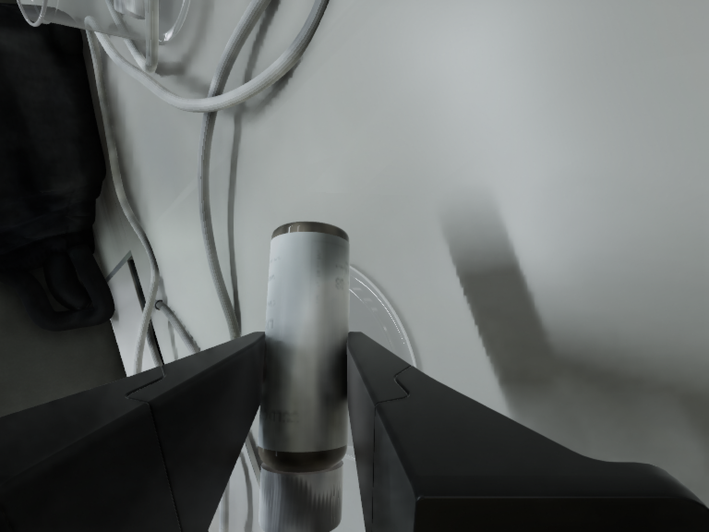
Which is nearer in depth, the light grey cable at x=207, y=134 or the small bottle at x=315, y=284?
The small bottle
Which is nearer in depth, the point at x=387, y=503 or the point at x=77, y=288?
The point at x=387, y=503
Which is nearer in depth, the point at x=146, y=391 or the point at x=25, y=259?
The point at x=146, y=391
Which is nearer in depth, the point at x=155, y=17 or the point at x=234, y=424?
The point at x=234, y=424
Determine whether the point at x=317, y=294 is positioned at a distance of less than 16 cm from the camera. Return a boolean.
True
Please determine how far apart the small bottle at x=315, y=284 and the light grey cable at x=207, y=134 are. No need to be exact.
18 cm
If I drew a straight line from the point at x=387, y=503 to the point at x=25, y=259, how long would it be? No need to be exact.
59 cm
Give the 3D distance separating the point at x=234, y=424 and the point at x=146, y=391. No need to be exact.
3 cm
